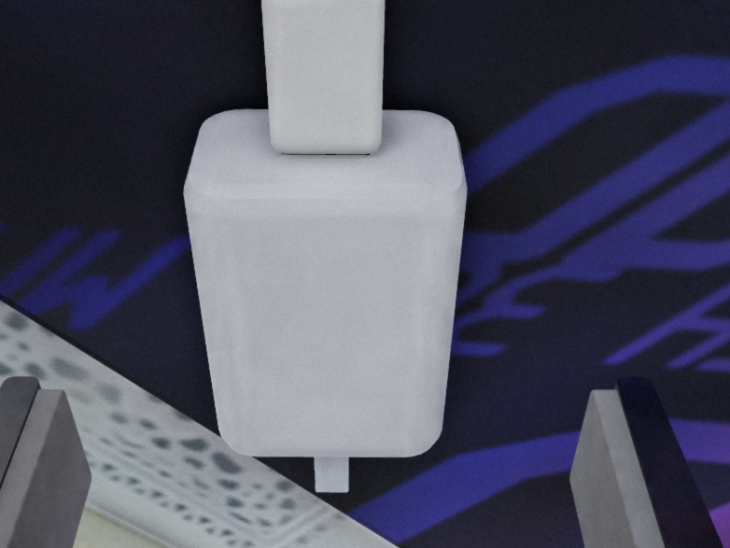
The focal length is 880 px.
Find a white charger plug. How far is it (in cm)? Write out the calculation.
Location: (335, 373)
Edge pixels: (199, 300), (455, 301)
Apparent span = √((455 - 199)² + (301 - 300)²) = 256 px
True span ≈ 3.8 cm
Distance from the camera = focal length × true span / apparent span = 880 × 3.8 / 256 = 13.1 cm
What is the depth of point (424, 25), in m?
0.129
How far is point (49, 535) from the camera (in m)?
0.103
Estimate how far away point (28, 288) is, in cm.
16.2
